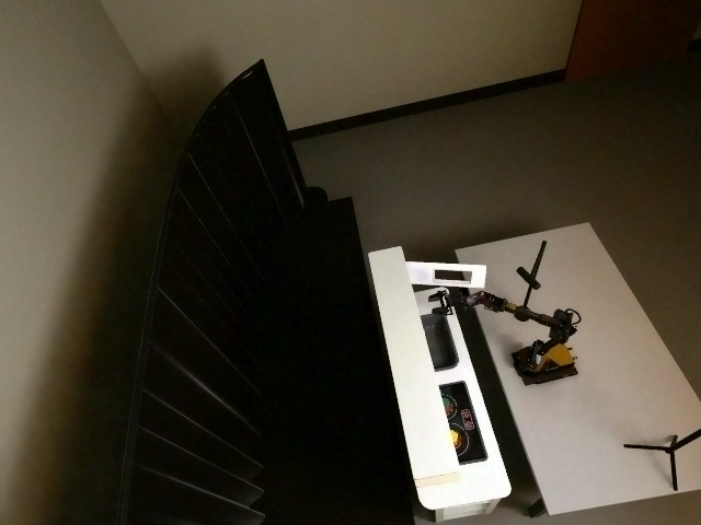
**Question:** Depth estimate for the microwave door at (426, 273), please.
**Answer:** The estimated depth of the microwave door at (426, 273) from the camera is 5.0 ft.

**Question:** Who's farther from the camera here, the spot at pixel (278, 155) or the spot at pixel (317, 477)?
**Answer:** Measured from the camera, the farther of the spot at pixel (278, 155) and the spot at pixel (317, 477) is the spot at pixel (278, 155).

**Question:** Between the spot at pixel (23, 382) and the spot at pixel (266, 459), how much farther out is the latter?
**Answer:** With the spot at pixel (23, 382) set to zero depth, the spot at pixel (266, 459) sits at 2.0 ft.

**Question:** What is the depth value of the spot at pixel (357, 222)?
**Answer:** The distance from the camera to the spot at pixel (357, 222) comes out to 9.5 ft.

